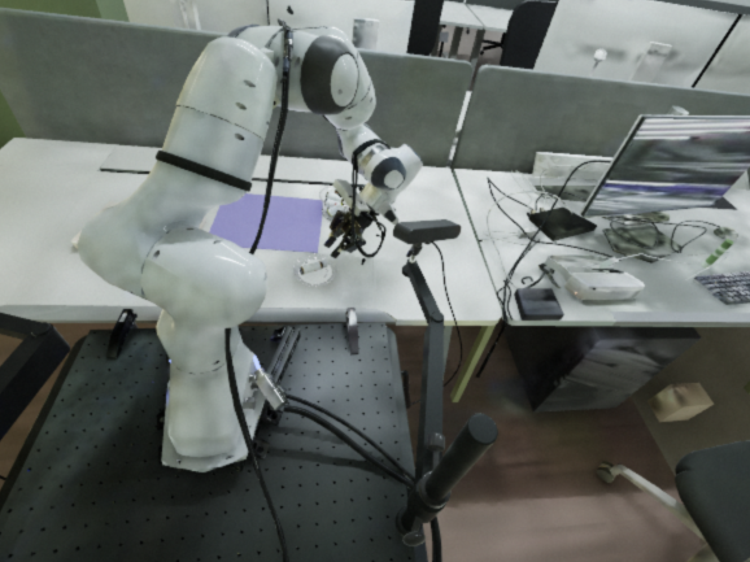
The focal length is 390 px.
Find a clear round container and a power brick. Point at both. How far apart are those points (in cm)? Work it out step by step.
Clear round container: pixel (314, 277), depth ≈ 110.4 cm
Power brick: pixel (537, 309), depth ≈ 109.7 cm
Difference across the image ≈ 63.2 cm
Depth difference = 110.4 - 109.7 = 0.7 cm
Distance = √(difference across the image² + depth difference²) = √(63.2² + 0.7²) = 63.2 cm
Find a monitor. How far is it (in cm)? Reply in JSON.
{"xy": [659, 174], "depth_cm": 126.7}
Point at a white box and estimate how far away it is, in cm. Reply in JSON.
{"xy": [587, 282], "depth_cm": 115.4}
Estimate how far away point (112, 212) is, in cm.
49.2
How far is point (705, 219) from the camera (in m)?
1.61
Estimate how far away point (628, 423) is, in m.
1.70
